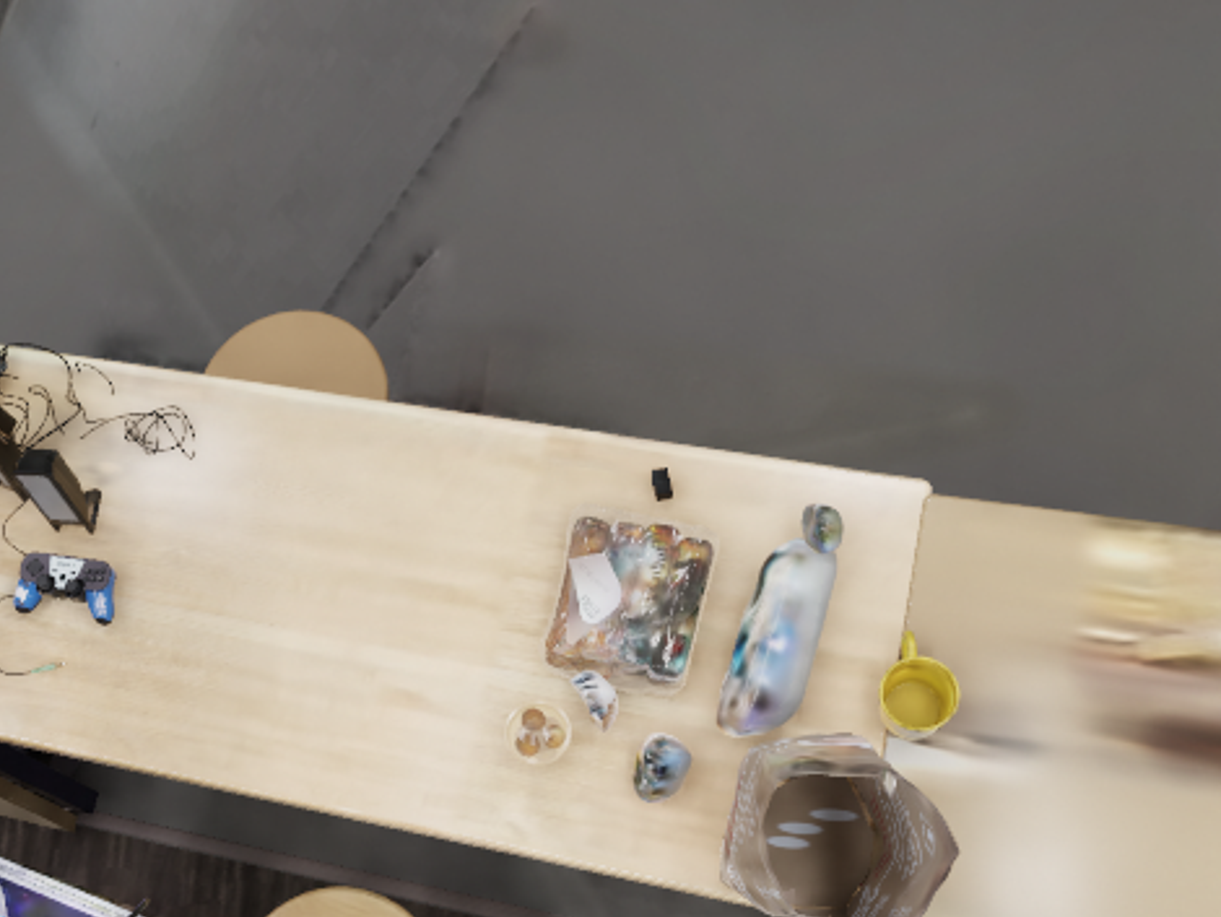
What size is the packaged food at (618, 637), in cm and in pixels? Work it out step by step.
Actual size ≈ 28.7 cm
Opposite edges: (597, 726), (649, 514)
Apparent size = √((649 - 597)² + (726 - 514)²) = 218 px
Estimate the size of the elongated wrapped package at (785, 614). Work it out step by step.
Actual size ≈ 30.3 cm
Opposite edges: (750, 734), (818, 504)
Apparent size = √((818 - 750)² + (734 - 504)²) = 240 px
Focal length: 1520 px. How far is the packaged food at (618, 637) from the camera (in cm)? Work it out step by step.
Distance = focal length · actual size / apparent size = 1520 · 28.7 / 218 = 200.1 cm
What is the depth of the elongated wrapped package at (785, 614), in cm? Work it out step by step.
Distance = focal length · actual size / apparent size = 1520 · 30.3 / 240 = 191.9 cm
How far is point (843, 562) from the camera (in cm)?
199.4
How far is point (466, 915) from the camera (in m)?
2.944
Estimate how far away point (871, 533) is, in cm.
199.7
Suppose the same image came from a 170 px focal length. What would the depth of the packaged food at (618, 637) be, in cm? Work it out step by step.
Distance = focal length · actual size / apparent size = 170 · 28.7 / 218 = 22.4 cm
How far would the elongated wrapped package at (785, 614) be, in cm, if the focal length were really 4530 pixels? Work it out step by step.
Distance = focal length · actual size / apparent size = 4530 · 30.3 / 240 = 571.9 cm
